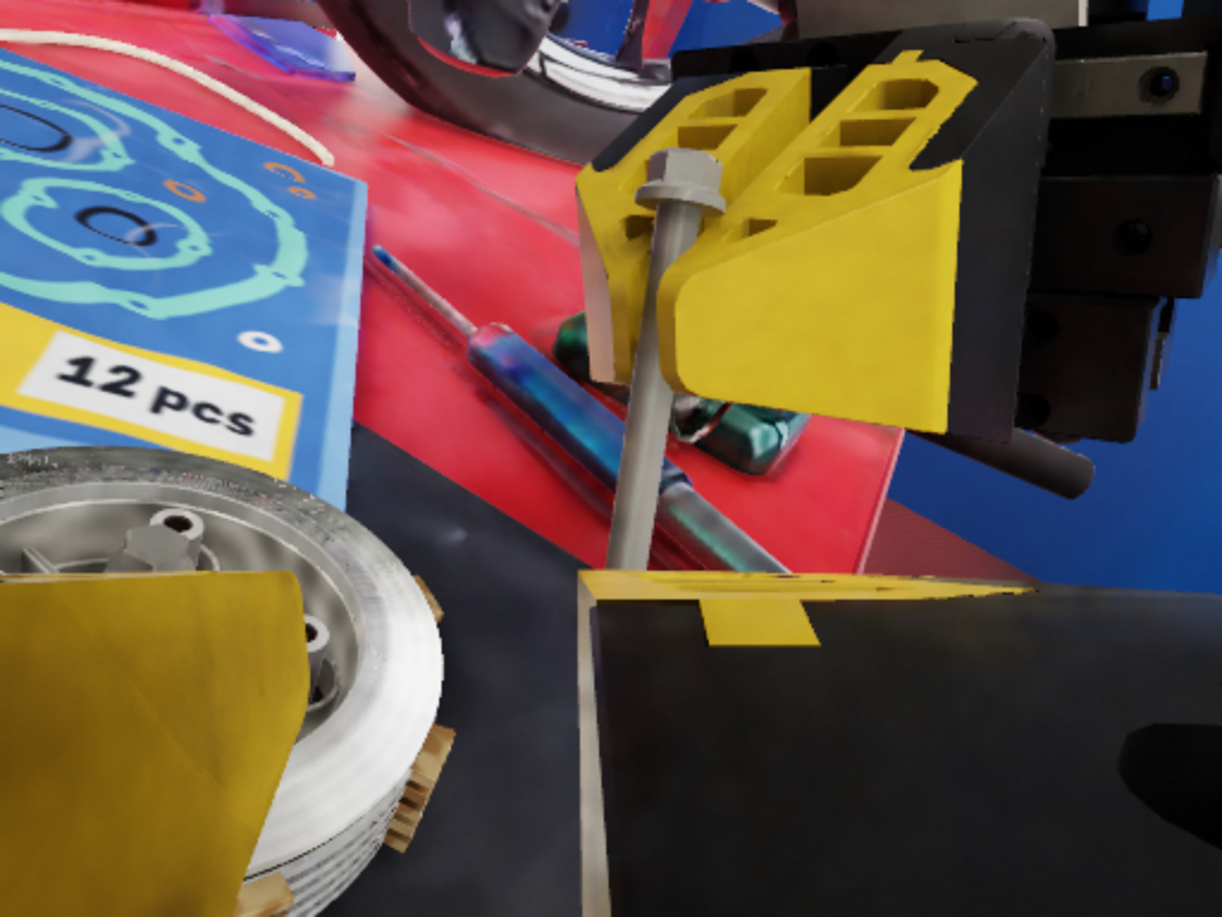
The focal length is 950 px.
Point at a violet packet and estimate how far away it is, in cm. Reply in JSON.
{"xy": [323, 53], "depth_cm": 72.5}
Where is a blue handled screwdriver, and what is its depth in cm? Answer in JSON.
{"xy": [564, 411], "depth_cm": 34.6}
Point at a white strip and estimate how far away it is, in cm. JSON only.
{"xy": [187, 70], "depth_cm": 56.5}
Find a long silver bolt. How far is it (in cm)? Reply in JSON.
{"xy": [679, 173], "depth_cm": 11.5}
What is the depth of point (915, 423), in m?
0.12
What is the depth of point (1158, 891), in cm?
1.9
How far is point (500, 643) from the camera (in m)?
0.25
